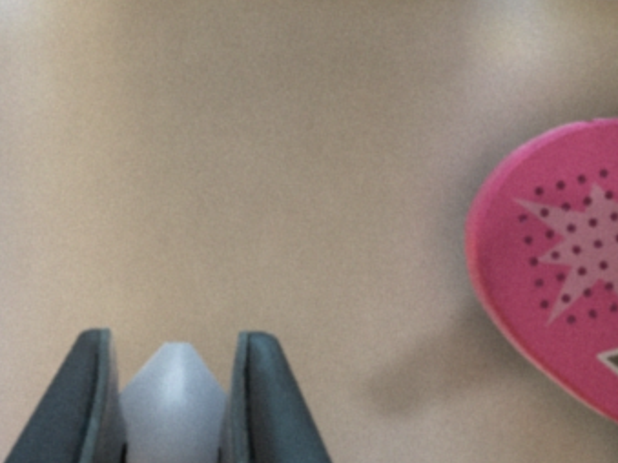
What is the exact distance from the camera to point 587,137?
155 mm

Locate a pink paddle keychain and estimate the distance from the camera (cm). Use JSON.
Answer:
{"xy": [584, 205], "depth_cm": 15.5}

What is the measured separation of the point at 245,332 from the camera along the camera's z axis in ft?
0.32

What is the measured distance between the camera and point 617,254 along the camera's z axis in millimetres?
156

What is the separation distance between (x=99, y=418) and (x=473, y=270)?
0.09 meters

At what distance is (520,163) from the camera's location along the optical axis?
0.503ft

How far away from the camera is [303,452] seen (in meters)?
0.08

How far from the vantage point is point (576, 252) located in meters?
0.16

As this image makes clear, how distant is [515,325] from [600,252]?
0.02 meters

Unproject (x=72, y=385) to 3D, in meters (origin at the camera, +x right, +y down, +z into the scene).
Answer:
(-0.023, 0.015, 0.088)

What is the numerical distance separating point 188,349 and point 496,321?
70 millimetres

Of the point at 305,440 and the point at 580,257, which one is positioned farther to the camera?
the point at 580,257

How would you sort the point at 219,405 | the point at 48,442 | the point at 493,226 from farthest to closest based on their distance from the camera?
the point at 493,226
the point at 219,405
the point at 48,442

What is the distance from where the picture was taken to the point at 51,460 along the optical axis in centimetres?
7.7

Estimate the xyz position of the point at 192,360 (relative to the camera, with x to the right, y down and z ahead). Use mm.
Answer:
(-13, 14, 103)

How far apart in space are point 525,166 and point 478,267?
18mm

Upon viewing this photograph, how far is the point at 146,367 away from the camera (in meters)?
0.10

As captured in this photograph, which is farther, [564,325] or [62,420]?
[564,325]
